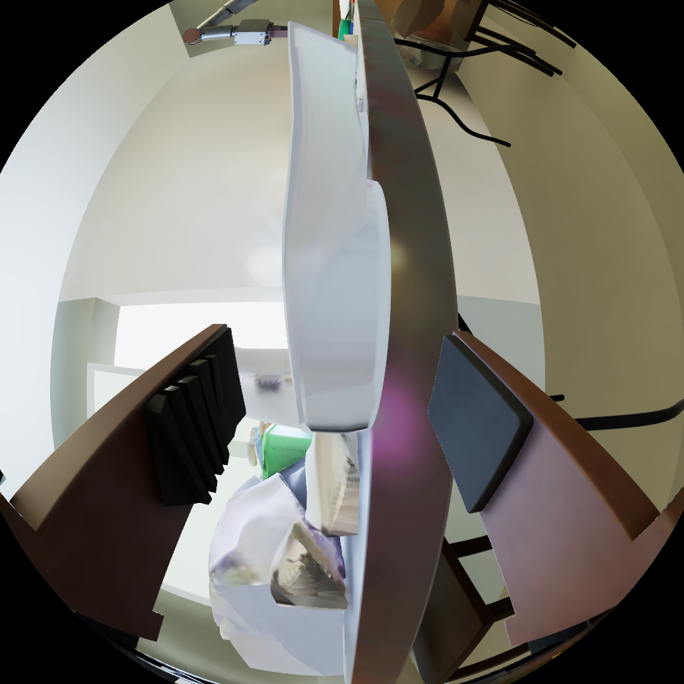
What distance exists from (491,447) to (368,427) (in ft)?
0.244

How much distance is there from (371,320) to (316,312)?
1.7 cm

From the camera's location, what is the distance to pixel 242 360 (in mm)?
258

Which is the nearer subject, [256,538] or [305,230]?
[305,230]

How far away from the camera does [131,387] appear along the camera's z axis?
0.033 m

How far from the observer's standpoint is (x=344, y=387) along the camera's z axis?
0.088 meters

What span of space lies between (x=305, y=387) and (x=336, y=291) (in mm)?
34

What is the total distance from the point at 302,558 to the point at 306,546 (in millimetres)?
26

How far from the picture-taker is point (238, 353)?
0.867 feet

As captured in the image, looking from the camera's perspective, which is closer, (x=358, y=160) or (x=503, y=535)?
(x=503, y=535)

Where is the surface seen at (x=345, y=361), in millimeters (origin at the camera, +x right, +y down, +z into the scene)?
(1, 6, 83)

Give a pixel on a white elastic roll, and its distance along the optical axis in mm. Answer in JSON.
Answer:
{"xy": [352, 228], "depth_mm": 78}

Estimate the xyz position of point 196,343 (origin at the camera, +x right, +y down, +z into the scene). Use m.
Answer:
(-0.031, 0.000, 0.050)

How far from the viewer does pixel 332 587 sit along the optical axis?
0.134m

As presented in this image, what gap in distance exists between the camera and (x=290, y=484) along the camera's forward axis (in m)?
0.308

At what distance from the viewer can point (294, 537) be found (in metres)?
0.165

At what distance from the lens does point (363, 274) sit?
7.9 cm
